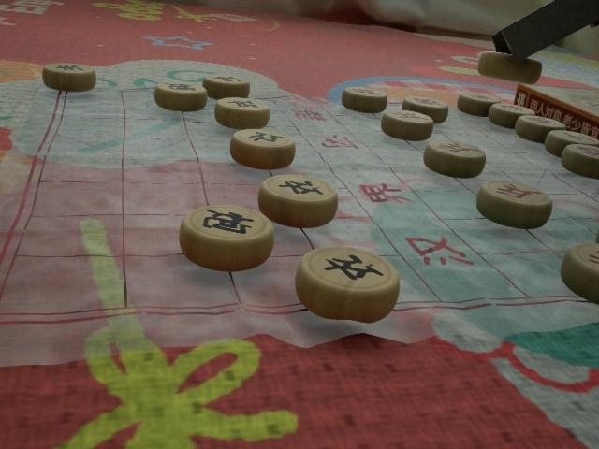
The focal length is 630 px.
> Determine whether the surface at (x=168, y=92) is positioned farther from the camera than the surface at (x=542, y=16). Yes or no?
Yes.
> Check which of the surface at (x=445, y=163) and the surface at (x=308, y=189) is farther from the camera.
The surface at (x=445, y=163).
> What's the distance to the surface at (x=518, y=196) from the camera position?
9.5 in.
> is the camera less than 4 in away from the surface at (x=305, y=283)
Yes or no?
No.
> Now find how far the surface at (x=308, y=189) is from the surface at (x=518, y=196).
3.3 in.
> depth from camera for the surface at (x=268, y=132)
11.1 in.
